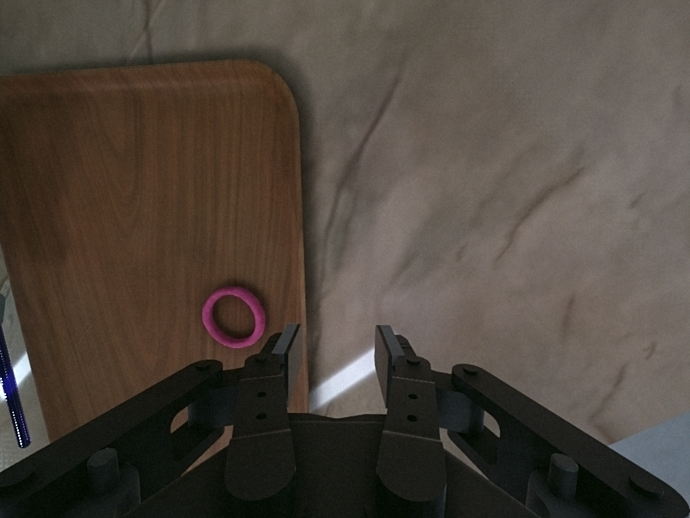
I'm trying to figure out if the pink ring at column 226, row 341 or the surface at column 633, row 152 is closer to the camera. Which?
It looks like the surface at column 633, row 152 is nearer.
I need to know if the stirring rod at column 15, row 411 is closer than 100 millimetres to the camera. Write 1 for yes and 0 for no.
0
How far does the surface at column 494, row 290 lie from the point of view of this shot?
Approximately 171 millimetres.
